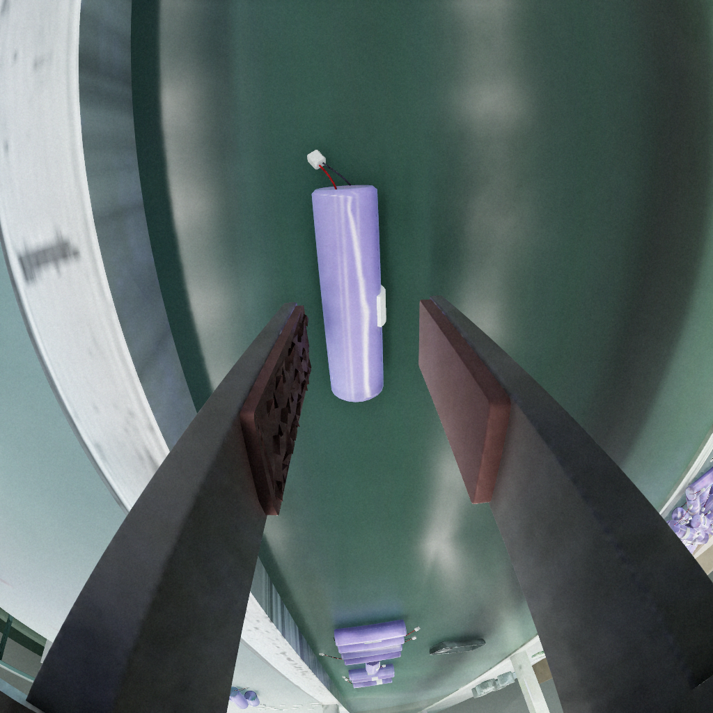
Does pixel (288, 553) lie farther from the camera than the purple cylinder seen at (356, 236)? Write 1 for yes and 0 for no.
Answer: 1
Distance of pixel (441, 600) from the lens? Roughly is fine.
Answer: Depth: 27 cm.
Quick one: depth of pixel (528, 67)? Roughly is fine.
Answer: Somewhere near 8 cm.
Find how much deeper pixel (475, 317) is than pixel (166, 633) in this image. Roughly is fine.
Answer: It's 11 cm deeper.
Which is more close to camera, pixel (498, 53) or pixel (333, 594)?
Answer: Pixel (498, 53), by the look of it.
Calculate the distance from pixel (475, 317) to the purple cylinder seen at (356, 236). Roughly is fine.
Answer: Approximately 6 cm.
